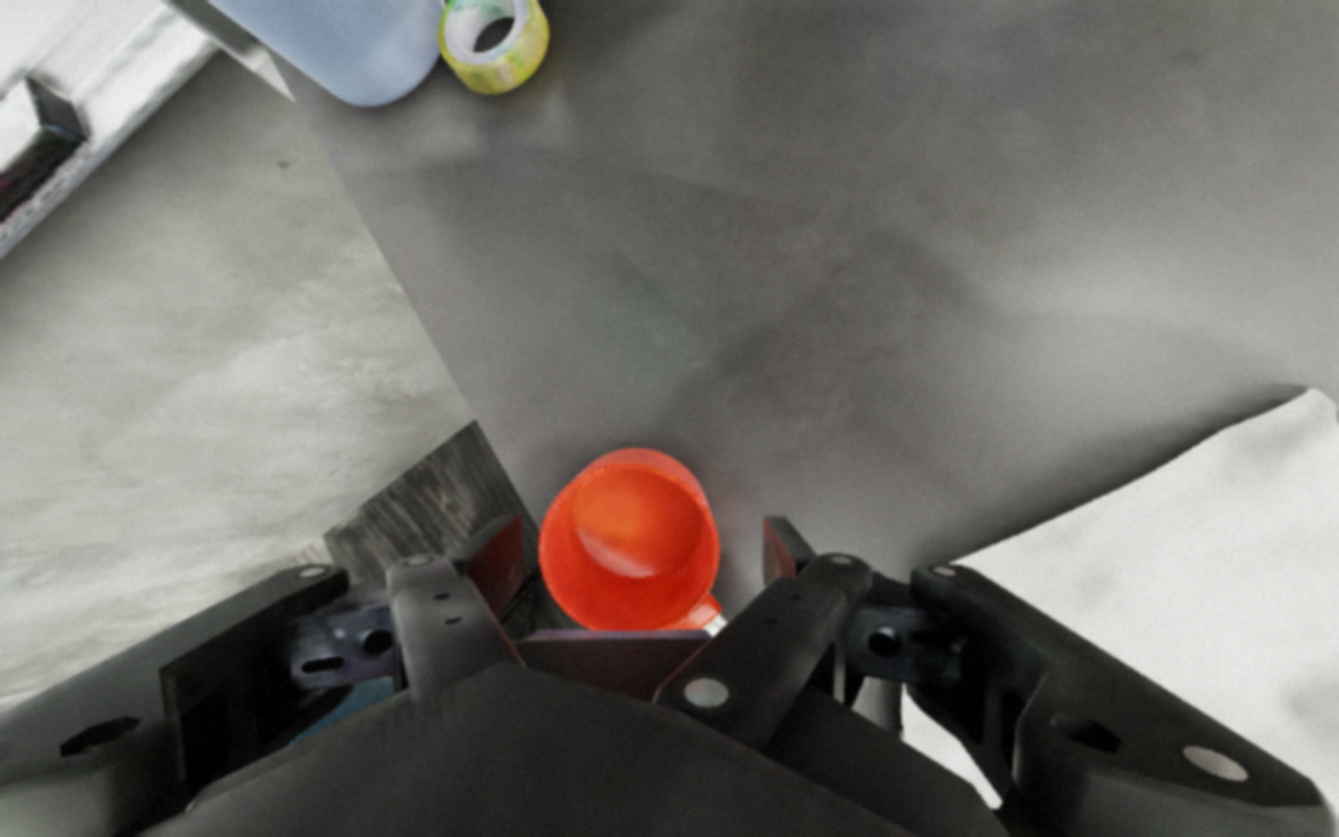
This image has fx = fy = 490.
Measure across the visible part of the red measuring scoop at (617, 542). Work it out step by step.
Physical size ~ 5.2 cm
Edges: (539, 542), (717, 542)
Size in the image = 717 - 539 = 178 px
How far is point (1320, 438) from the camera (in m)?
0.13
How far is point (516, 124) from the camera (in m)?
0.21
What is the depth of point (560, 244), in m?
0.20
